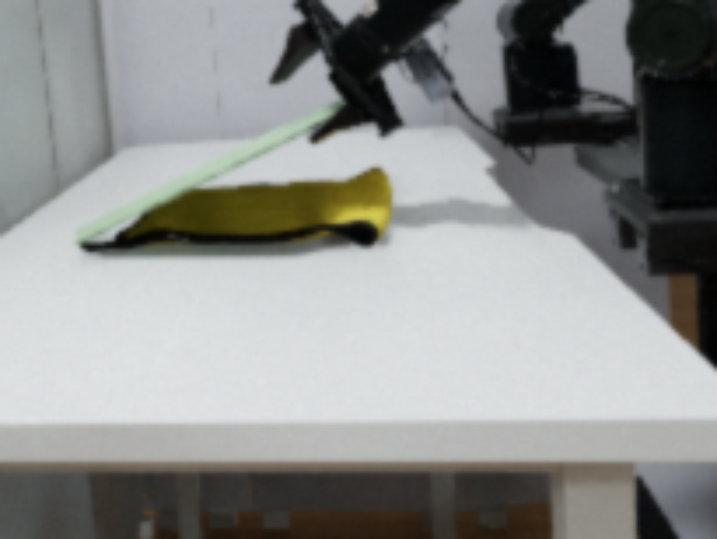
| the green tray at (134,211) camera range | 86.4cm |
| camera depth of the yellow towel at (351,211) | 94.7cm |
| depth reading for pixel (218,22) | 162.3cm |
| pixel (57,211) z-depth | 112.4cm |
